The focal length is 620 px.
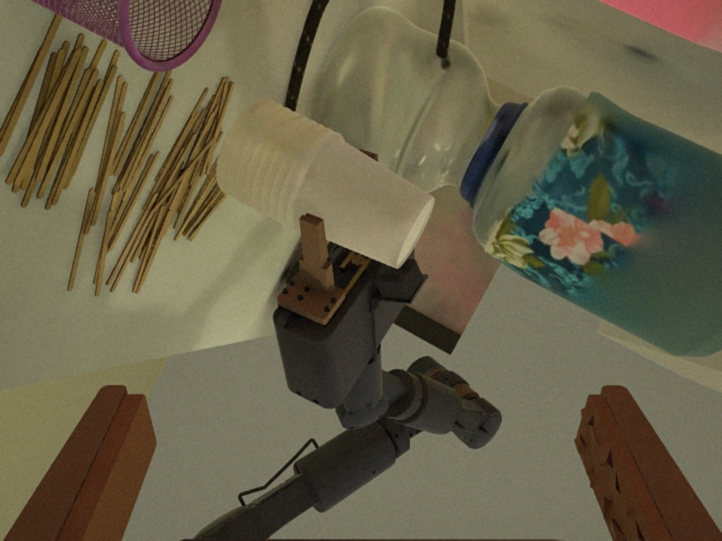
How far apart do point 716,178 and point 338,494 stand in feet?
1.996

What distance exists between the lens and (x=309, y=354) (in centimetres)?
41.4

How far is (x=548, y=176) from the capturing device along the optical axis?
2.504 ft

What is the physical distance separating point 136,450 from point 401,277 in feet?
1.050

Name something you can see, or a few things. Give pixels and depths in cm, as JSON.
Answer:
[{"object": "teal floral bottle", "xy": [627, 201], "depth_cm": 75.0}, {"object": "purple mesh cup", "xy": [206, 30], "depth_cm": 40.7}, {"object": "black braided hose", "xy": [313, 10], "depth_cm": 72.1}]

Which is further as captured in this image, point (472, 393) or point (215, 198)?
point (472, 393)

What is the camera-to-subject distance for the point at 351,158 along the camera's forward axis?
37.2 centimetres

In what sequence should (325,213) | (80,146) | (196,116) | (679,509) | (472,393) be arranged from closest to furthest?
(679,509), (325,213), (80,146), (196,116), (472,393)

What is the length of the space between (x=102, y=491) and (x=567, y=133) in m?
0.767

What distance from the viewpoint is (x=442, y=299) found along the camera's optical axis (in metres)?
1.081

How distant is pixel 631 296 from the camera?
2.578 feet

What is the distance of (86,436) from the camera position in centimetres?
9.2

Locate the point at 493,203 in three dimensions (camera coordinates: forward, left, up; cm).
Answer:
(81.1, -17.4, 8.9)

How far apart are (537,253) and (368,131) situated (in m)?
0.281

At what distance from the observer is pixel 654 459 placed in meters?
0.089

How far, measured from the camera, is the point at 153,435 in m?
0.106

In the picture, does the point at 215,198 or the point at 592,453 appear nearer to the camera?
the point at 592,453

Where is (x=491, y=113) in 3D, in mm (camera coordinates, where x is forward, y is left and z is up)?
(857, -181, 219)
